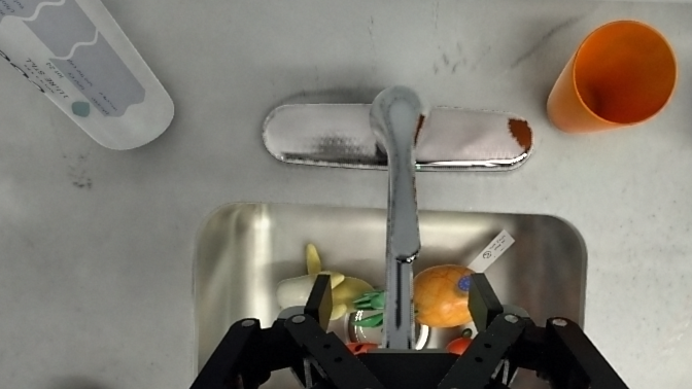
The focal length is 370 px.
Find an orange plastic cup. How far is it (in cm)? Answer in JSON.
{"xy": [633, 63], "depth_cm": 30.9}
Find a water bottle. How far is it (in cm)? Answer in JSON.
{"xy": [101, 77], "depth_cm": 27.6}
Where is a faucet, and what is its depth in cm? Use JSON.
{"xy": [401, 112], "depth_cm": 24.4}
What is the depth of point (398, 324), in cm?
21.7
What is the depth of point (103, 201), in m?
0.366
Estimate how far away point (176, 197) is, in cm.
36.5
